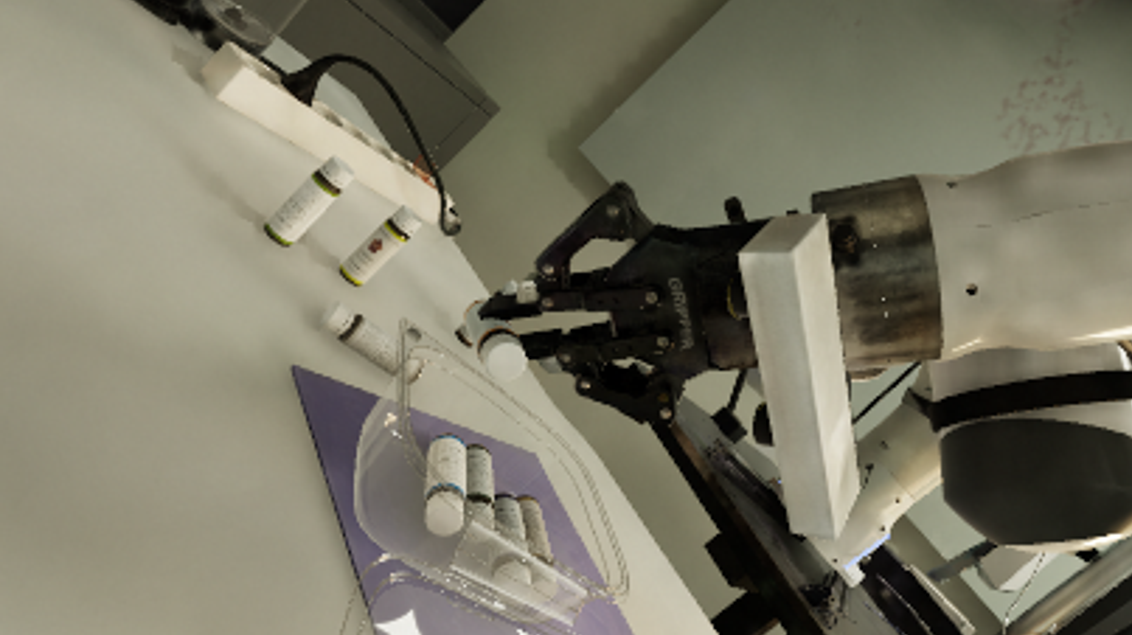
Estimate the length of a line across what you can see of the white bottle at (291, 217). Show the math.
Physical size: about 6.2 cm
Opposite edges: (271, 238), (328, 181)
Size in the image = sqrt((328 - 271)^2 + (238 - 181)^2) = 81 px
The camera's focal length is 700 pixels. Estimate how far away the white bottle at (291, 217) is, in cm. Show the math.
Depth = focal length * physical size / size in the image = 700 * 6.2 / 81 = 53.6 cm
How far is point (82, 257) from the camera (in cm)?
35.1
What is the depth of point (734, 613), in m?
1.277
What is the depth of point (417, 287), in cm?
70.8
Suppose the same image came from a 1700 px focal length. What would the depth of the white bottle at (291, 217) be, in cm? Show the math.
Depth = focal length * physical size / size in the image = 1700 * 6.2 / 81 = 130.1 cm
